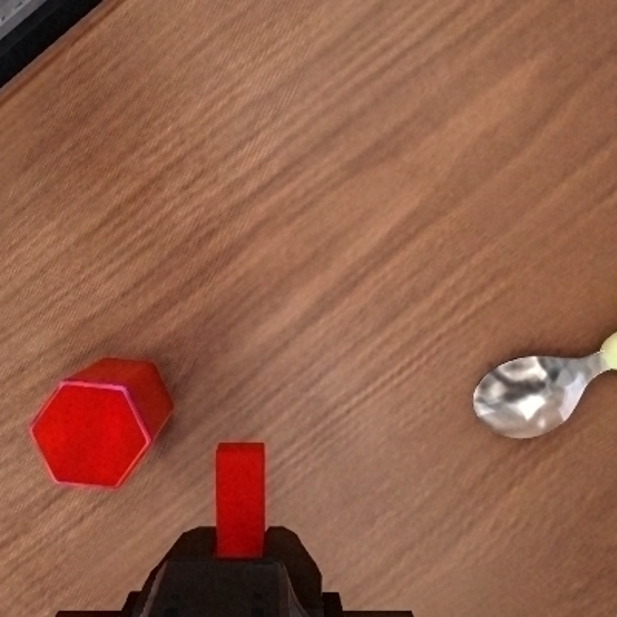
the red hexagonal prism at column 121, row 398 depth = 151 mm
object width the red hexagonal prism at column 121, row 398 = 36 mm
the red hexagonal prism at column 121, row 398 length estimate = 52 mm
